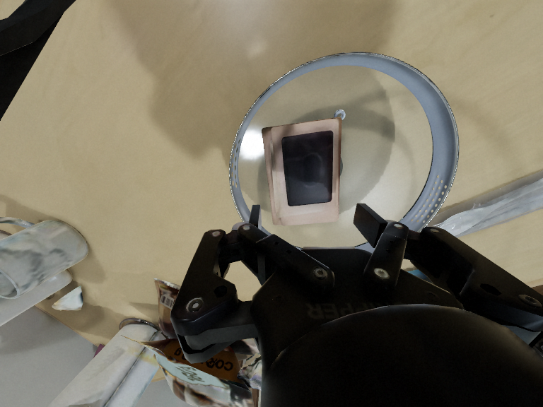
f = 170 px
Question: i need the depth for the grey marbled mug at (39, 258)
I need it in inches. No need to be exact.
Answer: 12 inches

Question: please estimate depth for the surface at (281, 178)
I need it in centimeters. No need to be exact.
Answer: 19 centimeters

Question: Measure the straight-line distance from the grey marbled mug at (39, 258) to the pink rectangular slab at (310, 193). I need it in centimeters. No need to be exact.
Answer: 46 centimeters

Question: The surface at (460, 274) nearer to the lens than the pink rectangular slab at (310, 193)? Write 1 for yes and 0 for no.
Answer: 1

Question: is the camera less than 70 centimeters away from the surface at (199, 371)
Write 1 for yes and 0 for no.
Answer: 1

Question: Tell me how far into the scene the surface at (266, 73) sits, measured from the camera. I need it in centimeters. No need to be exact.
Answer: 20 centimeters

